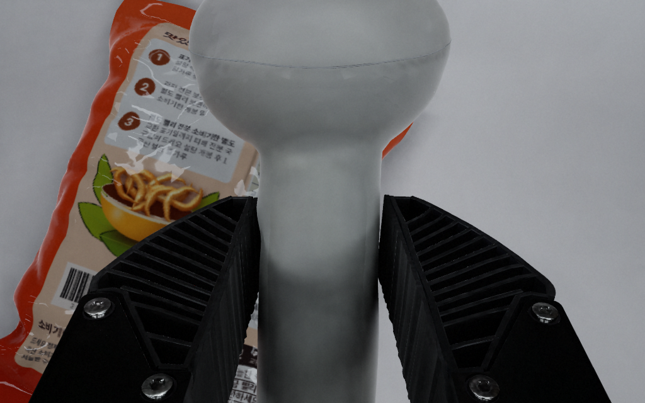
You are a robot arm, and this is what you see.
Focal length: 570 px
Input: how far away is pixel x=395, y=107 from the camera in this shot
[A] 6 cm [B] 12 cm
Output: B
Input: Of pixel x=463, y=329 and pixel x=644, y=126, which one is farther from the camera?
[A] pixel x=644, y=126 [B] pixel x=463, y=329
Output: A
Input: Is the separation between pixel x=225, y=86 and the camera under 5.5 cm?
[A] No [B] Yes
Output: A
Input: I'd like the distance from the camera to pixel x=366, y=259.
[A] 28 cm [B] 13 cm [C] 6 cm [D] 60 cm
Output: B
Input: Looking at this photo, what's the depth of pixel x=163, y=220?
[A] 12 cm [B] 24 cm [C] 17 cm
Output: B
